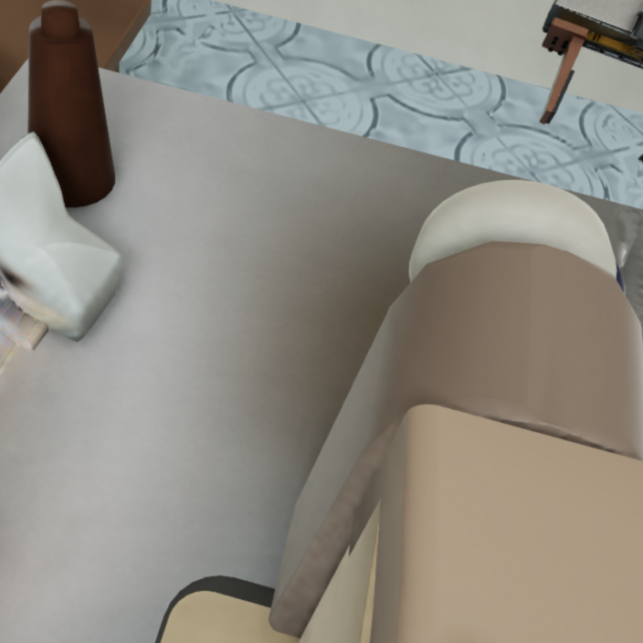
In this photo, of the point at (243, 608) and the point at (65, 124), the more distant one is the point at (65, 124).
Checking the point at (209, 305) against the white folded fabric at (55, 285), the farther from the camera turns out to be the point at (209, 305).
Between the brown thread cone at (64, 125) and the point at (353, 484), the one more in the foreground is the point at (353, 484).
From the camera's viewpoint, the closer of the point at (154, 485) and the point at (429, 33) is the point at (154, 485).
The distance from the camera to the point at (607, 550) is 20.0 cm.
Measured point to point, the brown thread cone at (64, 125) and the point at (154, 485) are 22.9 cm apart.
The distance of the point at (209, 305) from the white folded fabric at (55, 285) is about 10.3 cm.
